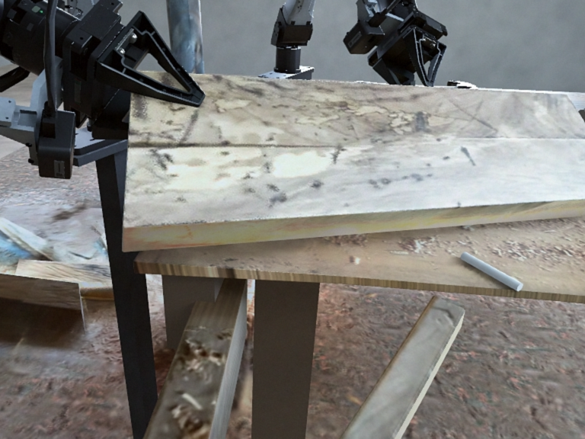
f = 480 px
z offset the point at column 432, row 62 from the point at column 2, row 83 (cm): 30.9
depth reading for the pale mottled wooden board @ column 368, row 142 (cm): 43.6
depth of the small white stick @ column 506, row 280 (cm): 43.6
the point at column 428, row 334 distance from lens (cm): 38.2
depth at the point at column 513, row 151 (cm): 50.3
